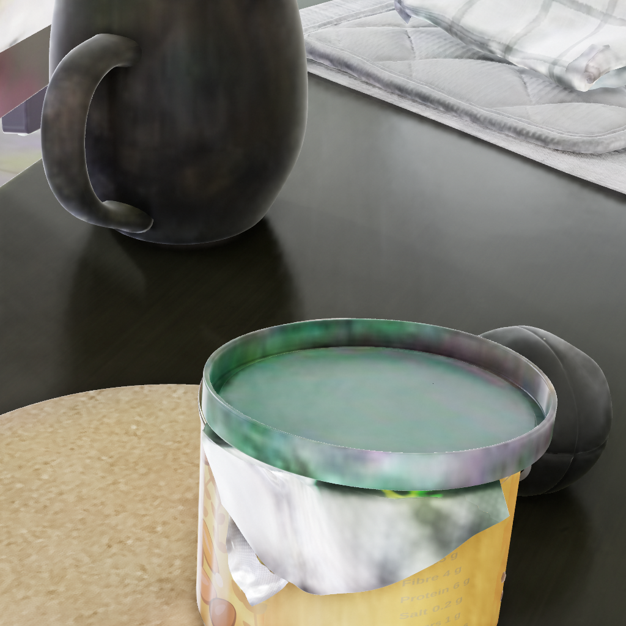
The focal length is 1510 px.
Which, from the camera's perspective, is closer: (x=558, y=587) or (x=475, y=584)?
(x=475, y=584)

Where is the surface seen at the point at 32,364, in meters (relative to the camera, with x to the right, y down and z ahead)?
(-0.099, 0.018, 0.534)

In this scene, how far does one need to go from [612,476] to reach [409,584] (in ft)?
0.47

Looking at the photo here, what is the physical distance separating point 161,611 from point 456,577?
8.6cm

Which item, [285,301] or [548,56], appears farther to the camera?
[548,56]

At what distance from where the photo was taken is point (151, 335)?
555 millimetres

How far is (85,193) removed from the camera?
555 mm

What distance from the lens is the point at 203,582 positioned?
0.40 m

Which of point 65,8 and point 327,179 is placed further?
point 327,179

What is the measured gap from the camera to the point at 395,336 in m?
0.41

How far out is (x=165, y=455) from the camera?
47.2cm

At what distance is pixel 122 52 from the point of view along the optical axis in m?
0.55

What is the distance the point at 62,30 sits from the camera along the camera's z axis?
579 millimetres

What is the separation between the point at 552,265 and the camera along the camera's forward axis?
24.23 inches

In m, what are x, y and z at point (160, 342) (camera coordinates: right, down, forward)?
(-0.056, 0.011, 0.551)

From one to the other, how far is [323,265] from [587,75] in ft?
0.68

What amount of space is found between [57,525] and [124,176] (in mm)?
183
